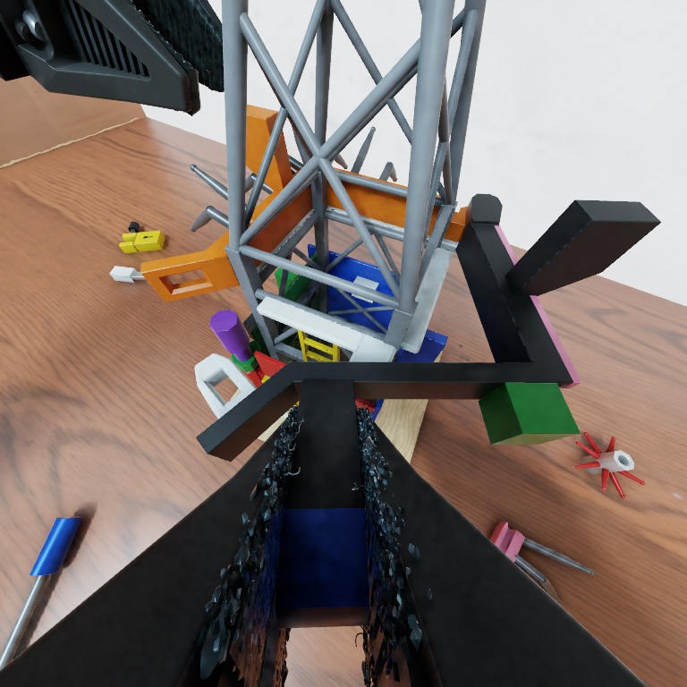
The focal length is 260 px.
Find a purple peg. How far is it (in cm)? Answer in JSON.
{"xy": [229, 329], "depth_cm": 14.3}
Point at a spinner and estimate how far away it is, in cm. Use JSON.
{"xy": [600, 462], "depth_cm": 24.3}
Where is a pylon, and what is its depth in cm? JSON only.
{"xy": [435, 32], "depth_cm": 5.4}
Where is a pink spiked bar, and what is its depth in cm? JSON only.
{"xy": [513, 538], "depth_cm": 21.7}
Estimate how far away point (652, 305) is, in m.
0.38
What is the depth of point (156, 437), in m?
0.26
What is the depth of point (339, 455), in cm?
6.7
